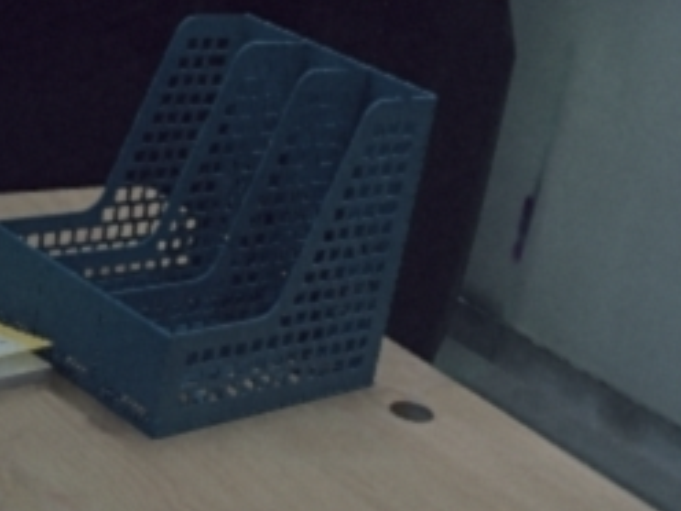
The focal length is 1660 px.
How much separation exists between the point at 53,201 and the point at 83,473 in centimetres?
59.0

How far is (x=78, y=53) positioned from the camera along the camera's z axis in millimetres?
2857

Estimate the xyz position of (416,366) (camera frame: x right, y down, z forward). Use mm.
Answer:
(71, 104, 1572)

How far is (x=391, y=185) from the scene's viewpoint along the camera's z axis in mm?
1468

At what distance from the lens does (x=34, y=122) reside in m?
2.84

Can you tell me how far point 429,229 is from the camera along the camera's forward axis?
2929mm

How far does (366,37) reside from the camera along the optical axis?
2.84 meters

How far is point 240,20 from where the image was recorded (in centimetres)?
156.7

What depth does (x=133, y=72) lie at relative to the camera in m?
2.95

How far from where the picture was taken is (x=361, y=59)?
2848mm

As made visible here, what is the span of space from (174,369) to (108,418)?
0.08 metres

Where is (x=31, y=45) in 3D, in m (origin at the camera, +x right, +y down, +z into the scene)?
(-0.518, -0.352, 2.770)

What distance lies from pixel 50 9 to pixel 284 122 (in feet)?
4.78

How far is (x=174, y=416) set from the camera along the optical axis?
1341 mm

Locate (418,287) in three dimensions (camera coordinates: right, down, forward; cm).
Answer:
(13.9, 5.5, 296.3)

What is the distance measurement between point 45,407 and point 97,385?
4.8cm

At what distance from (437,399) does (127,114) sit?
1.58m
